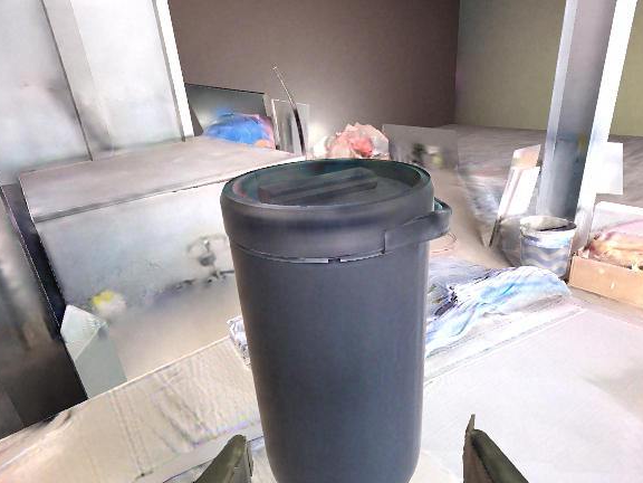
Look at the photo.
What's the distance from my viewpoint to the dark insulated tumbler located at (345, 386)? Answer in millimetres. Around 164 millimetres.
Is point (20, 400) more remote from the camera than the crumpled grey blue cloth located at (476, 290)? yes
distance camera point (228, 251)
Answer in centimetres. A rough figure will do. Its depth is about 168 centimetres.
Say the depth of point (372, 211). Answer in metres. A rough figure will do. Roughly 0.14 metres.
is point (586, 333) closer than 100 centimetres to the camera yes
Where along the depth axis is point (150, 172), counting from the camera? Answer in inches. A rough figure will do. That's 68 inches.
